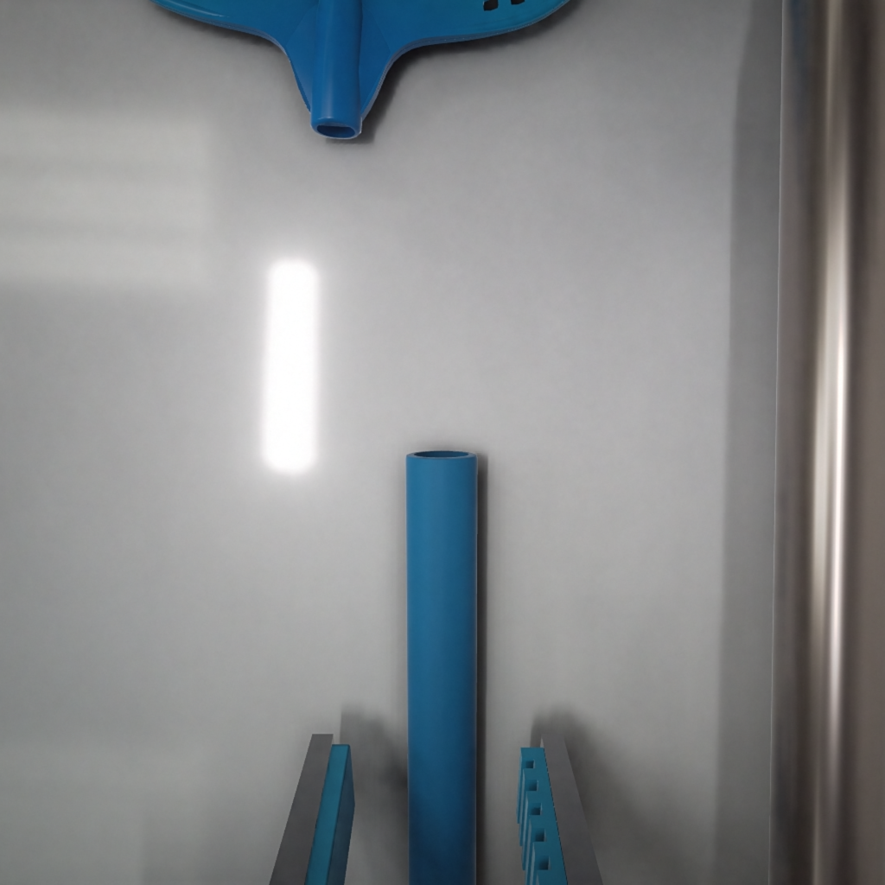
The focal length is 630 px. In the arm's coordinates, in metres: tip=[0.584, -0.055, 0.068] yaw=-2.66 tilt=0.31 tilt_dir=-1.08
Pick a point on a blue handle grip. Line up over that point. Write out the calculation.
Blue handle grip: at (442, 536)
Going straight down, the gripper lands at: (438, 747)
Offset right in the picture: about 0.001 m
Offset up in the picture: about 0.043 m
Picture right, in the arm's axes = (cos(yaw), sin(yaw)) = (cos(-2.66), sin(-2.66)) = (-0.886, -0.463)
Picture up, in the arm's axes = (-sin(yaw), cos(yaw)) = (0.463, -0.886)
Move = offset right * picture right + offset up * picture up = 0.001 * (-0.886, -0.463) + 0.043 * (0.463, -0.886) = (0.019, -0.039) m
Goal = tip + move = (0.584, -0.055) + (0.019, -0.039) = (0.603, -0.094) m
Length of the move = sqrt(0.019^2 + (-0.039)^2) = 0.043 m
Lined up before the move (within 0.02 m)? 0.043 >= 0.02, so no
